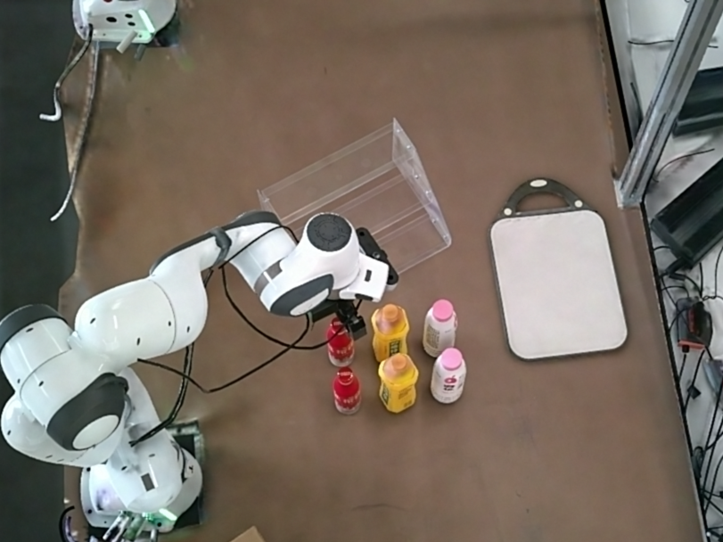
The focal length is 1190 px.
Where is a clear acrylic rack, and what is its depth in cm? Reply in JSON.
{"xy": [333, 183], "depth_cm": 232.1}
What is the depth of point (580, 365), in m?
2.357
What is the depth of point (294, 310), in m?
1.838
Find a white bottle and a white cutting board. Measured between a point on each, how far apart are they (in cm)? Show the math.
White bottle: at (451, 382), depth ≈ 219.2 cm
White cutting board: at (538, 313), depth ≈ 238.4 cm
Offset in the image plane ≈ 21.9 cm
Depth offset = 238.4 - 219.2 = 19.2 cm
Distance = sqrt(offset in the image plane^2 + depth offset^2) = sqrt(21.9^2 + 19.2^2) = 29.1 cm
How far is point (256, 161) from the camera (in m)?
2.508
